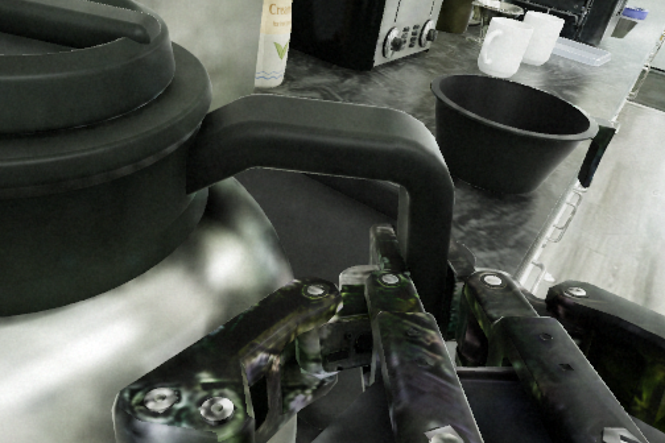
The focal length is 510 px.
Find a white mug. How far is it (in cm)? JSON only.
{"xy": [508, 42], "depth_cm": 91.8}
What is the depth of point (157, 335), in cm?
11.4
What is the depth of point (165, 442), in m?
0.081
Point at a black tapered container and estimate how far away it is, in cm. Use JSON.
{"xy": [491, 124], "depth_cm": 49.0}
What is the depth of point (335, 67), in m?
0.850
